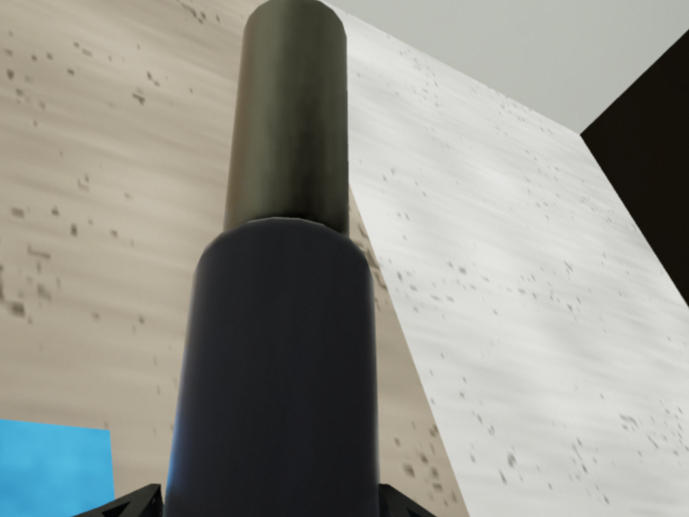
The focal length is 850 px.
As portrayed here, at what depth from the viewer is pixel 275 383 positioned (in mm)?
113

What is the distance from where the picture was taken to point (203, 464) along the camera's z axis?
0.359ft

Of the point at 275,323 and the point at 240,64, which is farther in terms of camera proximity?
the point at 240,64

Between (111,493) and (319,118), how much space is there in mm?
124

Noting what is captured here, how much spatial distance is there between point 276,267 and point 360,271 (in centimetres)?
1.5

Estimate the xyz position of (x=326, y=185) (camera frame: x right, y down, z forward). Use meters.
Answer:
(-0.003, -0.012, 0.144)

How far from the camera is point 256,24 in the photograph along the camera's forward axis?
169 millimetres

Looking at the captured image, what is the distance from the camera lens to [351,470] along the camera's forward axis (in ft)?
0.364

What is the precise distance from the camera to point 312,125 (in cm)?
15.0

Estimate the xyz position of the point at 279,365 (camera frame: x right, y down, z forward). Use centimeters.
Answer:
(-0.9, 1.4, 11.5)

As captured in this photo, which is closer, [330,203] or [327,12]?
[330,203]

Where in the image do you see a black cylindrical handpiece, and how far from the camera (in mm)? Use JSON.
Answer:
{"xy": [258, 333], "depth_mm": 118}

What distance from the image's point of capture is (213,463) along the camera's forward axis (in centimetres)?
10.8

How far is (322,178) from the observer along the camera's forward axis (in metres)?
0.144

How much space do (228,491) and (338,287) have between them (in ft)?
0.115

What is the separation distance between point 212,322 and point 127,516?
32mm

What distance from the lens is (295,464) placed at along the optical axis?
107mm

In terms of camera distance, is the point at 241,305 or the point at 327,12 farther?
the point at 327,12
